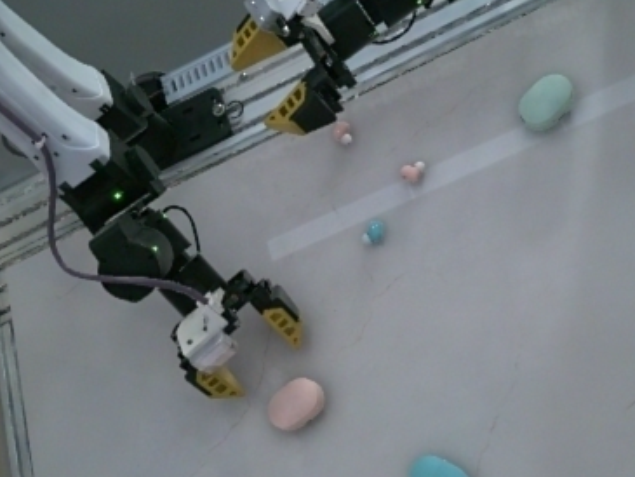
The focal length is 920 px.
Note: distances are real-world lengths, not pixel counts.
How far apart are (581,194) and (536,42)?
180mm

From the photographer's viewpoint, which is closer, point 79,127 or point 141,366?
point 79,127

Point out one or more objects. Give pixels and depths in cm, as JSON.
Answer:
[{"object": "mint charging case", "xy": [555, 94], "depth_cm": 92.1}, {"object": "pink charging case", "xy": [287, 401], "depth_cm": 93.8}]

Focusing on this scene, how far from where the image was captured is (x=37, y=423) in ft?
3.555

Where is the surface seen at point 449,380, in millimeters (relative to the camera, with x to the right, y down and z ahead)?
(131, 140, 908)

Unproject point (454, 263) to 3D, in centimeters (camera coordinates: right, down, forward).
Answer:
(14.1, 2.6, 94.1)

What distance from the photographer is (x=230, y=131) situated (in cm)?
109.5

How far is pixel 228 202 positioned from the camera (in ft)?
3.510

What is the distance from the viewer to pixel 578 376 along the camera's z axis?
86.1cm

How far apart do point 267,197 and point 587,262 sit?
366 mm

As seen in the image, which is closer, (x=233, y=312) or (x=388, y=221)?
(x=233, y=312)

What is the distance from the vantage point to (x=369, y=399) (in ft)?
3.065

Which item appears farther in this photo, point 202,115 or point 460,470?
point 202,115

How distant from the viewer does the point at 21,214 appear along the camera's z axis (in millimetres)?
1201

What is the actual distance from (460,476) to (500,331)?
14.6 centimetres

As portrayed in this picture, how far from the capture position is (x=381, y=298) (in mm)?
961

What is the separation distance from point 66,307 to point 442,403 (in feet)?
1.580

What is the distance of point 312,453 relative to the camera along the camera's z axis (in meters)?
0.941
